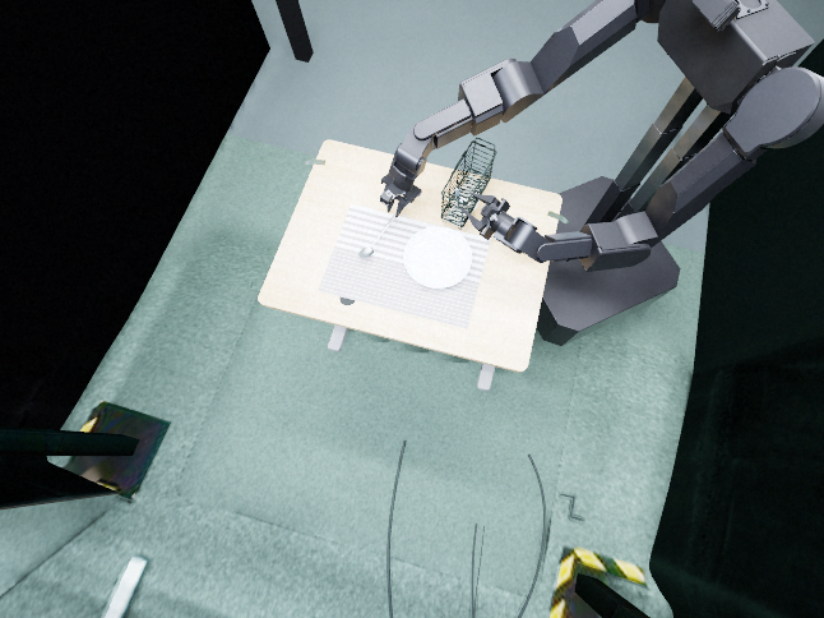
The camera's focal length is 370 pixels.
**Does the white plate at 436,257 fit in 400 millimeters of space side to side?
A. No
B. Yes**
B

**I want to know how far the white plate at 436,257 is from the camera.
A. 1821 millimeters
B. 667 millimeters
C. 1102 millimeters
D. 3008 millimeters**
C

